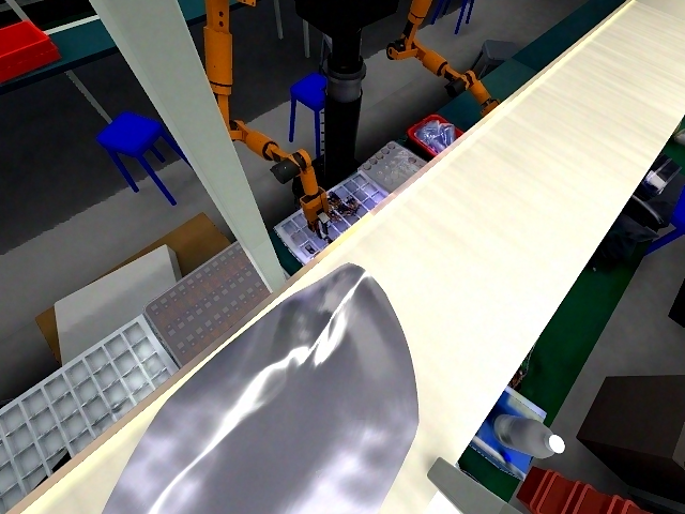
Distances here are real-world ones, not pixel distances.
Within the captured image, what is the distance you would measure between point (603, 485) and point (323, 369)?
1.95m

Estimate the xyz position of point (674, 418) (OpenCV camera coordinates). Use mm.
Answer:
(1443, 699, 1162)

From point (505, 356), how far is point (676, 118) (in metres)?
1.01

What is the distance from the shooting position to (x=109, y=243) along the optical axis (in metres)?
1.80

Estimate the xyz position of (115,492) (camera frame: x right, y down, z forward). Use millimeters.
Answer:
(-326, 336, 383)

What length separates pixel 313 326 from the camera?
47.9 cm

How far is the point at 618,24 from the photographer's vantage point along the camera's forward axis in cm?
106.8

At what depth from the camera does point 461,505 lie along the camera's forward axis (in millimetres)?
305

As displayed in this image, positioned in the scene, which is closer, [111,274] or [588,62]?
[588,62]

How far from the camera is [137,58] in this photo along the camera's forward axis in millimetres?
147

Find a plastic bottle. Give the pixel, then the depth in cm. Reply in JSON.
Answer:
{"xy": [538, 444], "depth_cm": 57.7}

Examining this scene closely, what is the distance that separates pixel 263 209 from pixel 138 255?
91.1 cm

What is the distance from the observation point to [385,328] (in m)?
0.49

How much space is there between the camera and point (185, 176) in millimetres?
2076

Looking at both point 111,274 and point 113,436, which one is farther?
point 111,274

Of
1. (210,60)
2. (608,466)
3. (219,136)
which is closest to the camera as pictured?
(219,136)

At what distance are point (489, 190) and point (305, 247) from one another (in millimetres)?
640

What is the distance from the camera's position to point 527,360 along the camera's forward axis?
0.88m
